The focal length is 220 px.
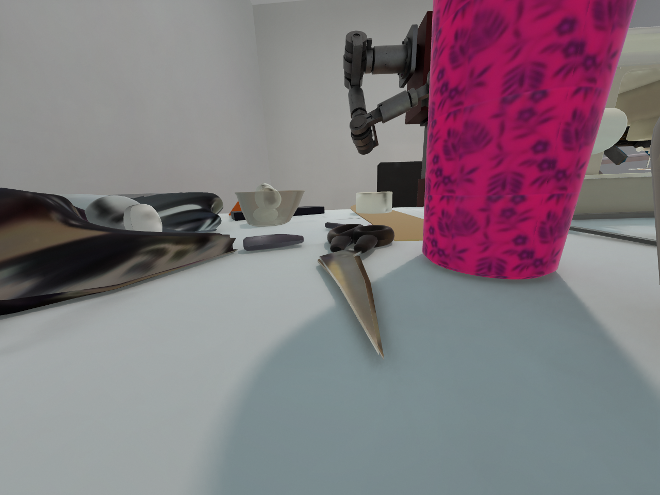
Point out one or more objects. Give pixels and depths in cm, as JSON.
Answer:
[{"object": "pink tumbler", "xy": [525, 80], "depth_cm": 11.1}, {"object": "translucent bowl", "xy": [265, 212], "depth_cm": 37.0}, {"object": "black handled scissors", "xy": [341, 260], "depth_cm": 17.0}]

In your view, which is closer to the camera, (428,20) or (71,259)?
(71,259)

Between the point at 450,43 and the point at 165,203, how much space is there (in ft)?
1.437

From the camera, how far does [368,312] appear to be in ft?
0.318

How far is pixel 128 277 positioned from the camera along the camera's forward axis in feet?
0.497

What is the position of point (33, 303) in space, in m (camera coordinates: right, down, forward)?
(-0.174, 0.033, 0.127)

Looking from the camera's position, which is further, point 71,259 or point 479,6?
point 71,259

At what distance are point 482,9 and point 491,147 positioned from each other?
7.0 centimetres

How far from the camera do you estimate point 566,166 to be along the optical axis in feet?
0.391

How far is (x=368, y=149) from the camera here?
80.2 centimetres

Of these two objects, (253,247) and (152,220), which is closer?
(253,247)

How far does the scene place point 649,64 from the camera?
32.9 cm

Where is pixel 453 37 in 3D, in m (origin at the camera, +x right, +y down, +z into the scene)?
(0.074, -0.126, 0.129)

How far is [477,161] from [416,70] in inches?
36.71

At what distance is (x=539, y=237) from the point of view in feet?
0.427

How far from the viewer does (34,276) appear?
0.131 m

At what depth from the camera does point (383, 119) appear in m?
0.701

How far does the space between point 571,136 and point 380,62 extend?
910mm
